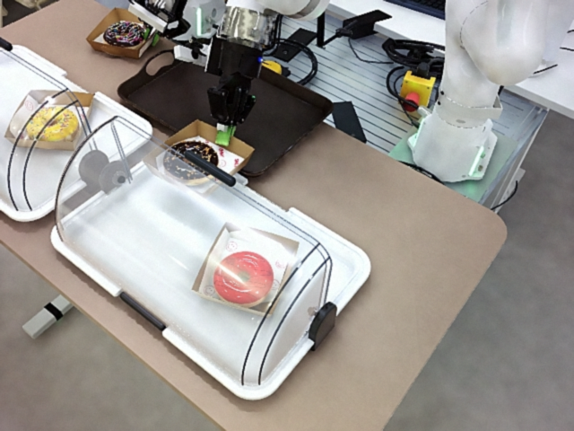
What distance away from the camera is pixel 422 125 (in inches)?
47.56

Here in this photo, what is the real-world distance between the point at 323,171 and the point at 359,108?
15.56 inches

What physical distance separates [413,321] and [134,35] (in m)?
0.88

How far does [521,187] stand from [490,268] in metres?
0.47

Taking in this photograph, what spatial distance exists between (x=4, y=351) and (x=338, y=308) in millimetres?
1369

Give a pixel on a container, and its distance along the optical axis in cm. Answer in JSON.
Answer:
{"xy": [202, 259], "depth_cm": 71.7}

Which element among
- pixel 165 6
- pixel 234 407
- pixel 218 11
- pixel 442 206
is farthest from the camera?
pixel 218 11

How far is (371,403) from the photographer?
0.77m

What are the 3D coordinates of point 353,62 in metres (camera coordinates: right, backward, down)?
(0.183, -1.510, -0.418)

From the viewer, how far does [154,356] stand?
0.80 metres

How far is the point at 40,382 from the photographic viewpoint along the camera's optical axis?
168.8 cm

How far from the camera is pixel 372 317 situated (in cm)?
85.8

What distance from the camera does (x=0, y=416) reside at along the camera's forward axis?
1.62 metres

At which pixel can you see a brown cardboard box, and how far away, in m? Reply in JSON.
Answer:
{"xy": [206, 134], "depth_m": 1.002}

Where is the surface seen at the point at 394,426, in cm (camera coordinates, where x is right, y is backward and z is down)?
(31.9, -164.5, 63.0)

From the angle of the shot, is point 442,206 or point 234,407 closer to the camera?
point 234,407

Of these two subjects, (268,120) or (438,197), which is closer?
(438,197)

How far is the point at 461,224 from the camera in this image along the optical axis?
0.98 m

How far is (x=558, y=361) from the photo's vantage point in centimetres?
180.1

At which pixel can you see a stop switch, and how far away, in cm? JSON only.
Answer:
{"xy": [413, 92], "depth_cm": 134.9}
